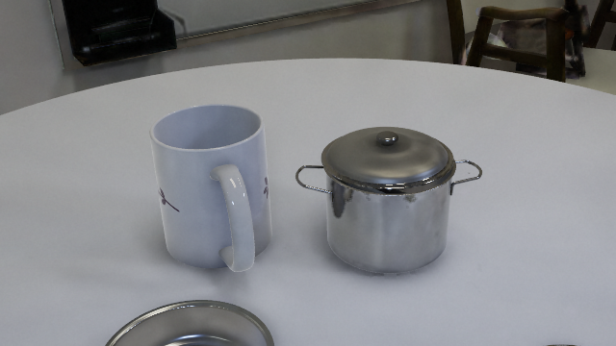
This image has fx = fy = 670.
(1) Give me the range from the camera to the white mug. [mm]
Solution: Roughly 466 millimetres.
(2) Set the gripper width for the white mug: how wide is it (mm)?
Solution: 79 millimetres
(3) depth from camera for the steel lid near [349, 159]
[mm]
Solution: Approximately 467 millimetres.
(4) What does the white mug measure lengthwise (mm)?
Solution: It's about 125 millimetres long.
